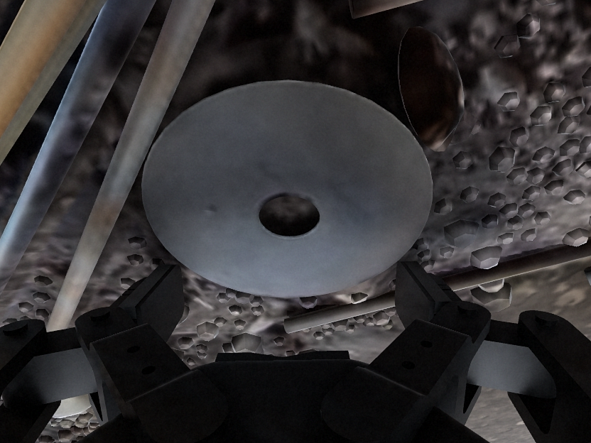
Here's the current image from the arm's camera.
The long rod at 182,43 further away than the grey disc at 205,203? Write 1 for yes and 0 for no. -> 0
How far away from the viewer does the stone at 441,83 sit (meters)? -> 0.090 meters
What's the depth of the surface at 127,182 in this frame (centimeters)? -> 11.0 centimeters
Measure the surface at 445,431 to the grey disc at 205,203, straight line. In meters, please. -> 0.088 meters
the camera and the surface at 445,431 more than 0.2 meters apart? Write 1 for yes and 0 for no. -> 0
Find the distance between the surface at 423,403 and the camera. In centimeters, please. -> 6.1 centimeters
